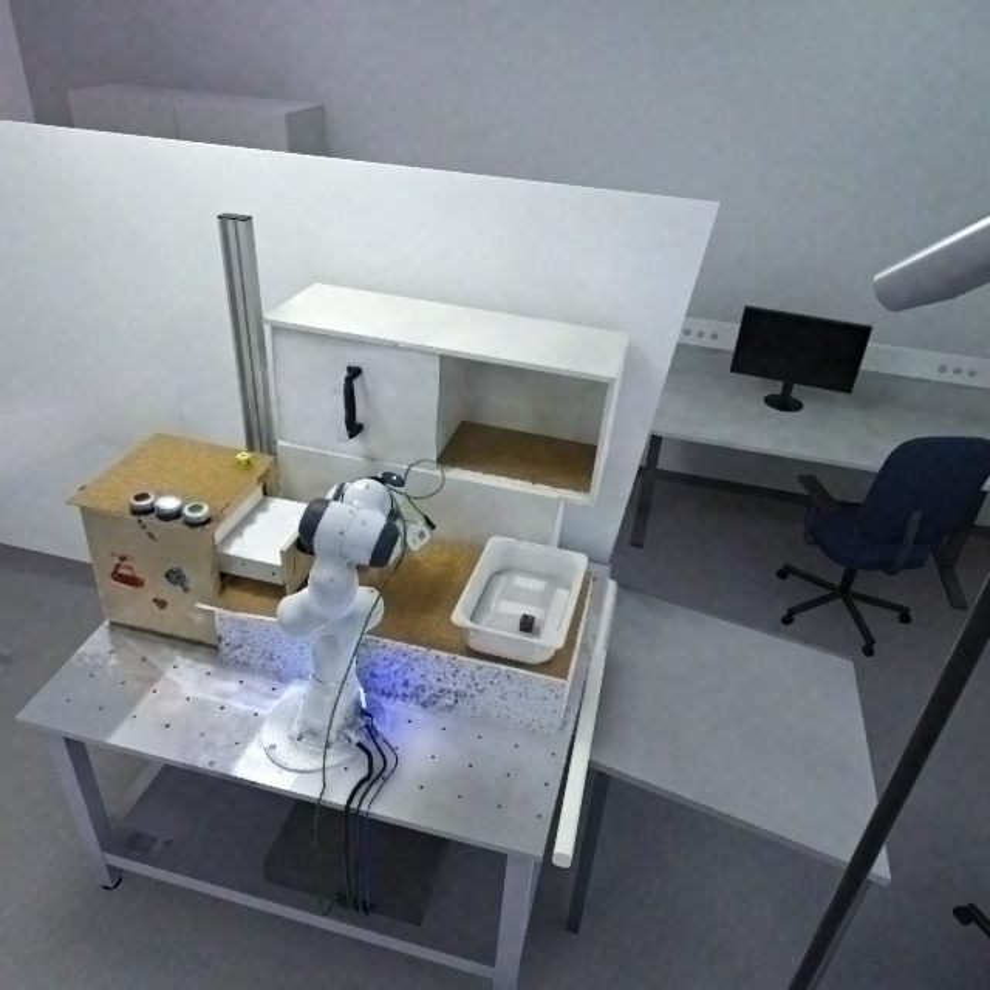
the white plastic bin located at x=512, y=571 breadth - 0.29 m
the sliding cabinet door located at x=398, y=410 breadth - 0.49 m
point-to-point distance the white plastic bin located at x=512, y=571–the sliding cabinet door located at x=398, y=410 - 0.58 m
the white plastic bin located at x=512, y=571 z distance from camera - 2.39 m
